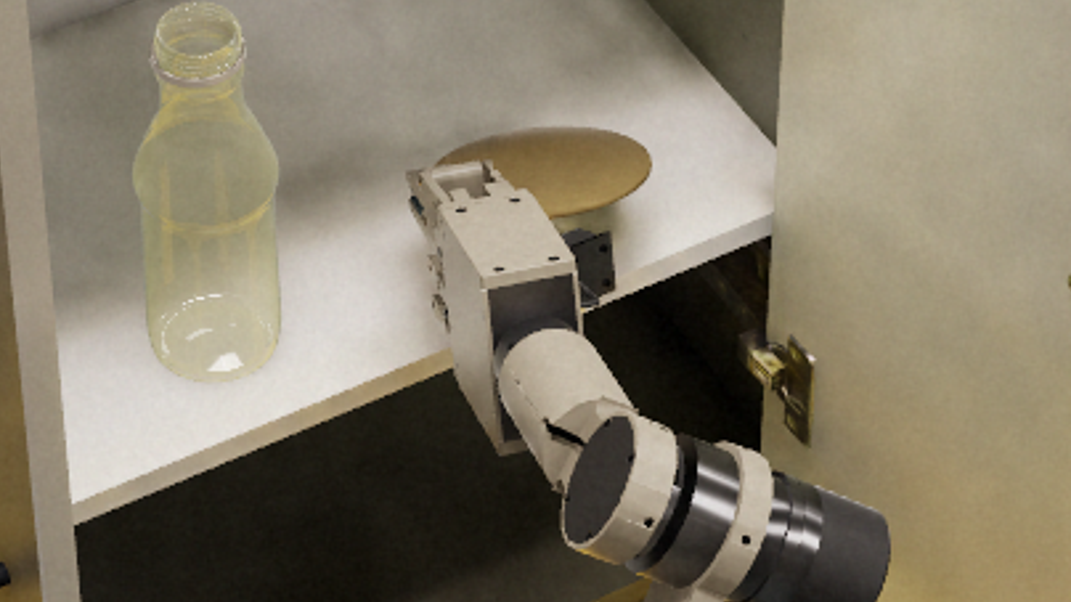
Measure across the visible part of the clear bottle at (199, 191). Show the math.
True span ≈ 5.8 cm
Edges: (138, 193), (275, 190)
Span in pixels = √((275 - 138)² + (193 - 190)²) = 137 px
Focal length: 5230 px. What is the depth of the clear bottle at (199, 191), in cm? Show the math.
Depth = focal length · true span / span in pixels = 5230 · 5.8 / 137 = 221.4 cm
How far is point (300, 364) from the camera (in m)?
2.290
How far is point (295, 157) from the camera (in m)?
2.386
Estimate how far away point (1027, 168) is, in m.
2.149
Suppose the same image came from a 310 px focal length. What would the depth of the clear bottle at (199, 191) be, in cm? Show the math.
Depth = focal length · true span / span in pixels = 310 · 5.8 / 137 = 13.1 cm
